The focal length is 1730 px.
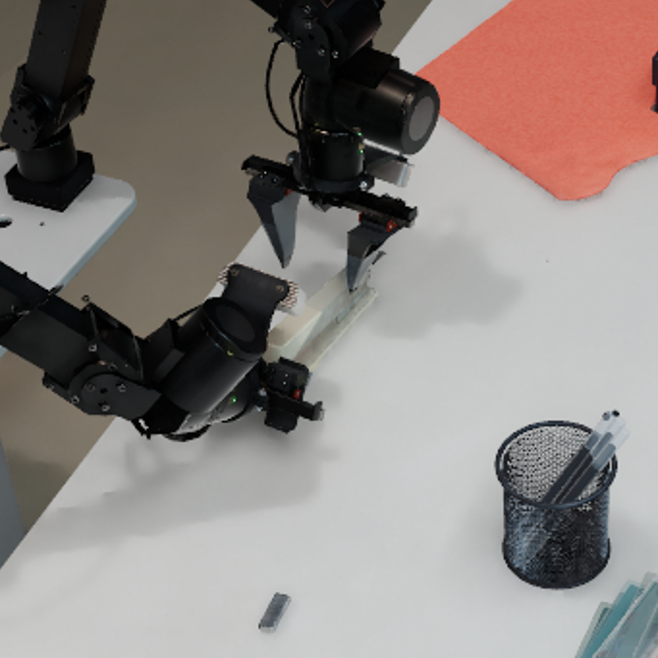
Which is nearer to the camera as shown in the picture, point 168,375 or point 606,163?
point 168,375

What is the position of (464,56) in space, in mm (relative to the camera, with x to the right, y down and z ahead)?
(150, -302, 1910)

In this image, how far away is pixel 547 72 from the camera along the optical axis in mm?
1870

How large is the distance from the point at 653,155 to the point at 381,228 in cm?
38.6

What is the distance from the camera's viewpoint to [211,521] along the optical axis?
1425 mm

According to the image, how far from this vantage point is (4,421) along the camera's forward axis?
8.709ft

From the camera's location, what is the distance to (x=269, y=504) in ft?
4.702

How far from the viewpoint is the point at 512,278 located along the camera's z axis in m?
1.623

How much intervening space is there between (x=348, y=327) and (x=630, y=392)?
265mm

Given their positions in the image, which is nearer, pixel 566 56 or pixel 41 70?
pixel 41 70

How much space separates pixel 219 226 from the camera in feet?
9.765

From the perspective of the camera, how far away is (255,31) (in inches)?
135.96

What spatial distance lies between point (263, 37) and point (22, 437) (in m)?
1.149

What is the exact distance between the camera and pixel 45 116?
1.706 meters

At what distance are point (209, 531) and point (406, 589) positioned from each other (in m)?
0.176

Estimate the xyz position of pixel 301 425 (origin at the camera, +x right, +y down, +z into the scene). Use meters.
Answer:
(-0.023, 0.084, 1.501)

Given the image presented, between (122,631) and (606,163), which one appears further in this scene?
(606,163)
